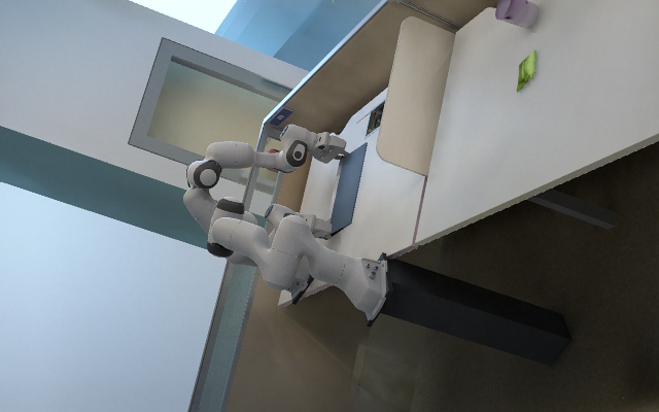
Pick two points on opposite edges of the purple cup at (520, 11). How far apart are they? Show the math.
Physical span ≈ 12.9 cm
Edge pixels: (497, 4), (537, 17)
Span in pixels = sqrt((537 - 497)^2 + (17 - 4)^2) = 42 px
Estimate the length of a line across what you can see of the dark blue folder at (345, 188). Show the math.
Physical span ≈ 36.1 cm
Edge pixels: (337, 232), (353, 150)
Span in pixels = sqrt((353 - 337)^2 + (232 - 150)^2) = 84 px
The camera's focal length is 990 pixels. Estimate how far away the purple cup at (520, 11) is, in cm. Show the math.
Distance = focal length * physical span / span in pixels = 990 * 12.9 / 42 = 304.1 cm
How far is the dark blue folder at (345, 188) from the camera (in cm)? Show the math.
Distance = focal length * physical span / span in pixels = 990 * 36.1 / 84 = 425.5 cm
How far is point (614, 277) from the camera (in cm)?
342.8
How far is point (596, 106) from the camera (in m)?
2.425
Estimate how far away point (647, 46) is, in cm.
229.9
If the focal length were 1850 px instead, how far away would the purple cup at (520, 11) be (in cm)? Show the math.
Distance = focal length * physical span / span in pixels = 1850 * 12.9 / 42 = 568.2 cm
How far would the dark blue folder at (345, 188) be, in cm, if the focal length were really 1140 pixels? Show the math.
Distance = focal length * physical span / span in pixels = 1140 * 36.1 / 84 = 489.9 cm
